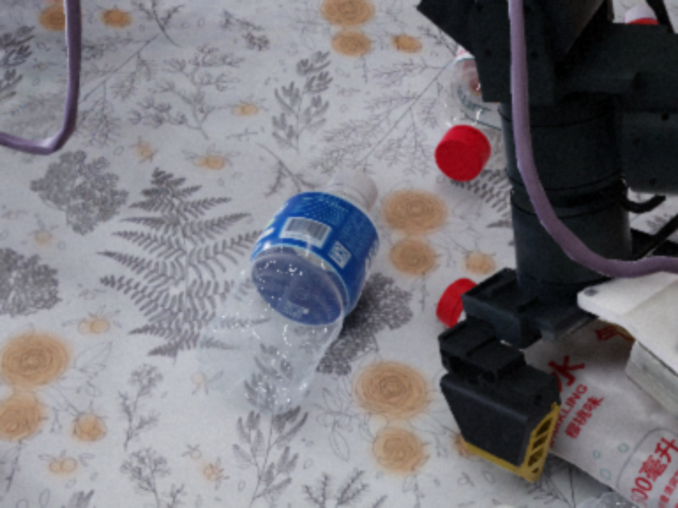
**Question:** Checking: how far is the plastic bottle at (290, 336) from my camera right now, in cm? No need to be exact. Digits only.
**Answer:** 76

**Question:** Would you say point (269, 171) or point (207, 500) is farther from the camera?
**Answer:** point (269, 171)

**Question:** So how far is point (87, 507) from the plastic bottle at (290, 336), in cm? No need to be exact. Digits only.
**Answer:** 13

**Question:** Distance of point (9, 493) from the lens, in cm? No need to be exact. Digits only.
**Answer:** 75

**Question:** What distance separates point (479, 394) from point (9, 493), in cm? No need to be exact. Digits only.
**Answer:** 24

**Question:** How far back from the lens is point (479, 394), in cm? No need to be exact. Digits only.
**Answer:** 73

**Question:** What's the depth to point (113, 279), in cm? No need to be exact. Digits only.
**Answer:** 86

